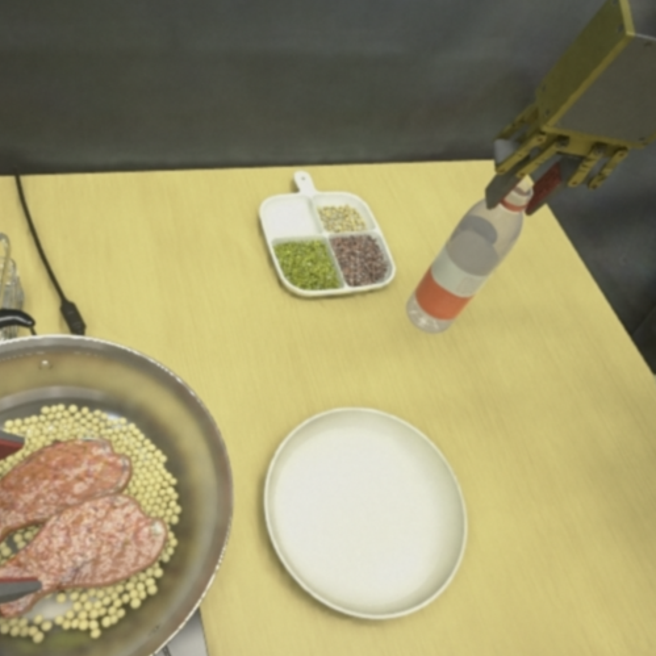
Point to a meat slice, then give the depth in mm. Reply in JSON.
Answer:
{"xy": [66, 479], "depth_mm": 494}

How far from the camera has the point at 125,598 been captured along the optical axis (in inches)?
18.30

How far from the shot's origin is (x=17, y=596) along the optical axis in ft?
1.083

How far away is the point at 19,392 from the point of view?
0.516m

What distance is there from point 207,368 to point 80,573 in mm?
262

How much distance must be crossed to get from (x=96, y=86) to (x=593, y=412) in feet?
2.456

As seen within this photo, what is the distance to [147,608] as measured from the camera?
1.521ft

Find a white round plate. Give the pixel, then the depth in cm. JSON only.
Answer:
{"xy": [385, 544], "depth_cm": 60.6}

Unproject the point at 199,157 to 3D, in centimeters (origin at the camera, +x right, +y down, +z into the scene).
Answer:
(-19.3, -25.6, 89.8)

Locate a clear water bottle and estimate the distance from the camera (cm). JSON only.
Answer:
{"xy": [447, 276], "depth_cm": 65.9}

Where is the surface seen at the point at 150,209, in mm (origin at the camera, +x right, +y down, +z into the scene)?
(-229, -152, 769)

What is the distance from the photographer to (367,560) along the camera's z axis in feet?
1.944

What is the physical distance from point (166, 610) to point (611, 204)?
1226 millimetres

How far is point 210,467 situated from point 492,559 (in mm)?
331

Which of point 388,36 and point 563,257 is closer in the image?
point 388,36

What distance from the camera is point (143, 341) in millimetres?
664

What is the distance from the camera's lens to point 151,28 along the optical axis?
0.710m

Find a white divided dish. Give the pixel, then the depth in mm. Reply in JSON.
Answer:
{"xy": [287, 209], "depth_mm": 825}

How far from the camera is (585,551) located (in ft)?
2.187

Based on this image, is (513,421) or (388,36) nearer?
(513,421)

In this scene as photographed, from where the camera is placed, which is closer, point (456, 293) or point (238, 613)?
point (238, 613)

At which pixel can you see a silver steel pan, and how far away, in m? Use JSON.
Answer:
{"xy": [66, 368], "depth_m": 0.517}
